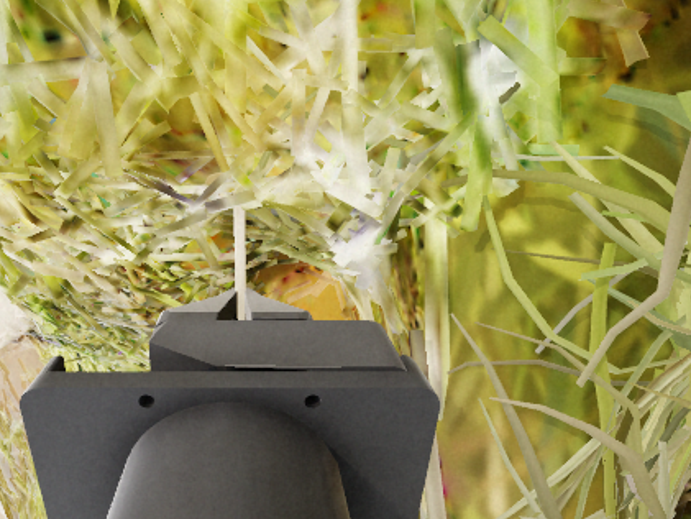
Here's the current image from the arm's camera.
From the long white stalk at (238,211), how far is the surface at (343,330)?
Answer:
distance from the long white stalk at (238,211) to the surface at (343,330) is roughly 0.075 meters
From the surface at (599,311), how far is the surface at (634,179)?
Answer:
distance from the surface at (599,311) to the surface at (634,179) is roughly 0.047 meters
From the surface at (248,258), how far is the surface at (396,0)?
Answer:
distance from the surface at (248,258) to the surface at (396,0) is roughly 0.124 meters
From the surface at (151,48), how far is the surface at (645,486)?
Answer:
distance from the surface at (151,48) to the surface at (645,486) is roughly 0.227 meters
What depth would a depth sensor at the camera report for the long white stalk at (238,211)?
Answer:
Along the camera's viewing axis, the long white stalk at (238,211) is 0.161 meters out.
